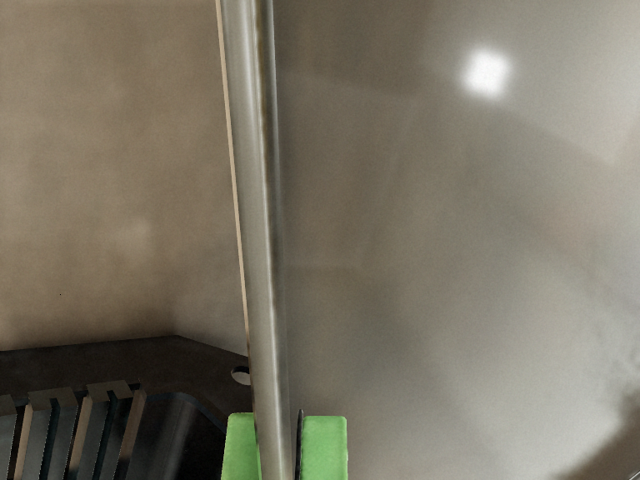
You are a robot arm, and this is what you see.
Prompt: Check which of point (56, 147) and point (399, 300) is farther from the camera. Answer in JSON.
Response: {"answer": "point (56, 147)"}

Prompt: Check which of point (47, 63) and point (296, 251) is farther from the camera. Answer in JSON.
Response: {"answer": "point (47, 63)"}

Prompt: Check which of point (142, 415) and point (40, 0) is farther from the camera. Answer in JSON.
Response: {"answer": "point (142, 415)"}

